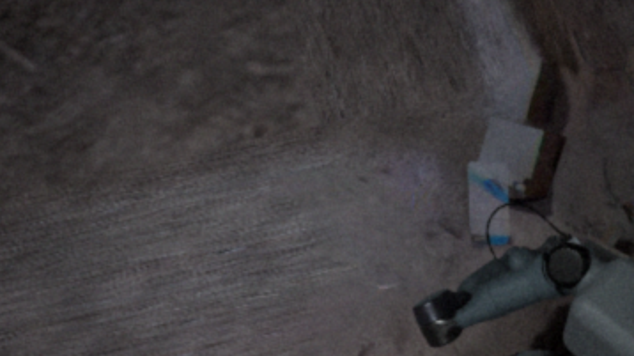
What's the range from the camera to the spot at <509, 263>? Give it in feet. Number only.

8.5

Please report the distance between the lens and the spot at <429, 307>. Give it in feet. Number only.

7.7

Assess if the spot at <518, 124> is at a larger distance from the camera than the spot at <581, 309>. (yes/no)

yes

